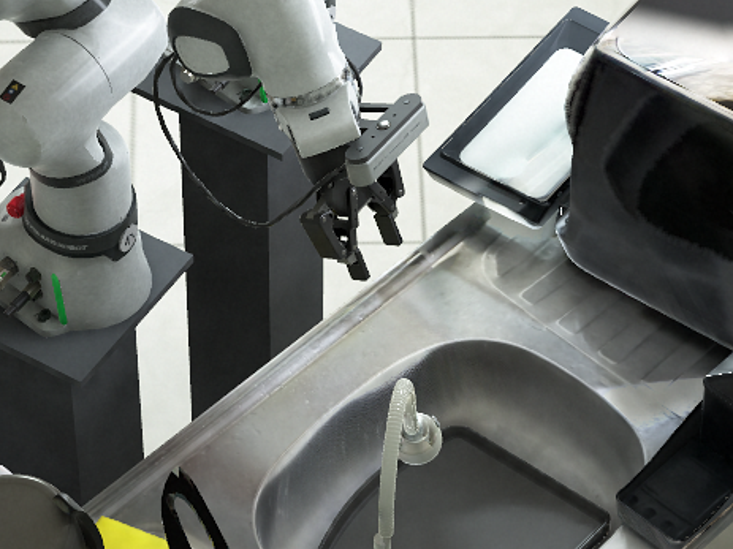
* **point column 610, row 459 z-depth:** 374cm.
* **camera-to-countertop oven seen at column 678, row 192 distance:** 360cm.
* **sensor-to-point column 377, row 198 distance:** 343cm.
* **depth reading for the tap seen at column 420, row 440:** 332cm.
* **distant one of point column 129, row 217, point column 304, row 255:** Point column 304, row 255.
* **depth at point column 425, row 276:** 384cm.
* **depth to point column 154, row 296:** 380cm.
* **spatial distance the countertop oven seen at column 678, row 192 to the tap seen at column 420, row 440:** 48cm.
